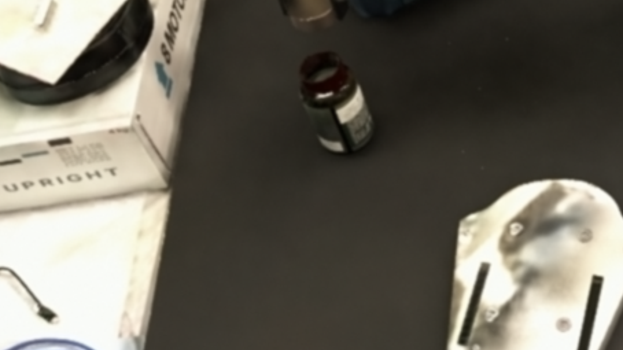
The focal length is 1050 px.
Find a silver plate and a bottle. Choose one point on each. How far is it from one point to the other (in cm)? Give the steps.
Silver plate: at (560, 235), depth ≈ 103.4 cm
Bottle: at (327, 98), depth ≈ 112.5 cm
Offset across the image ≈ 27.7 cm
Depth offset = 112.5 - 103.4 = 9.1 cm
Total distance = sqrt(offset across the image^2 + depth offset^2) = sqrt(27.7^2 + 9.1^2) = 29.2 cm
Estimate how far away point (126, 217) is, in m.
1.257
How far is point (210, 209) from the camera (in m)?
1.196
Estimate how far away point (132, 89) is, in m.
1.218
